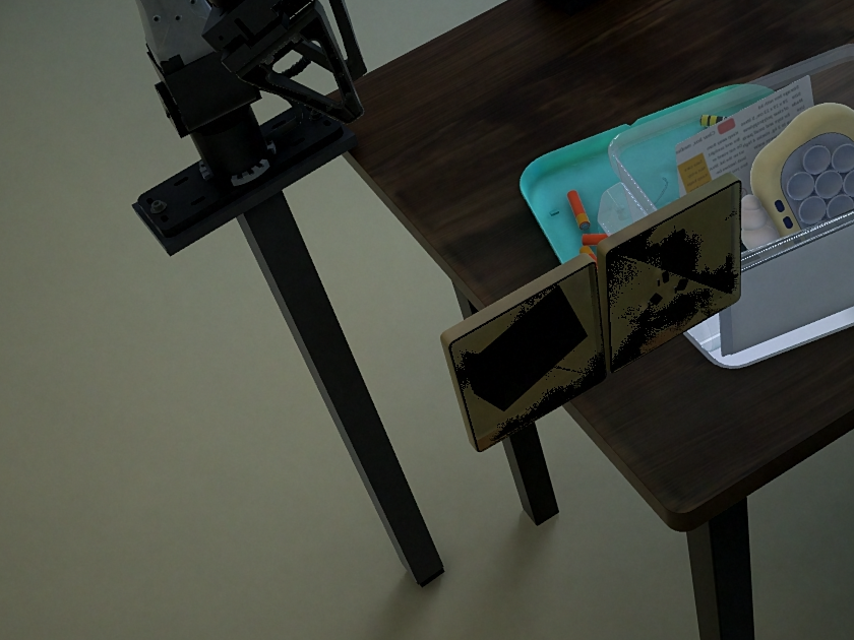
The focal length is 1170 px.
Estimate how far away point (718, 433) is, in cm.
83.1
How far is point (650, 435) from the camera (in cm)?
84.3
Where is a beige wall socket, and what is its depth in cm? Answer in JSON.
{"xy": [535, 350], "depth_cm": 58.1}
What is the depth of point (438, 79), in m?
1.181
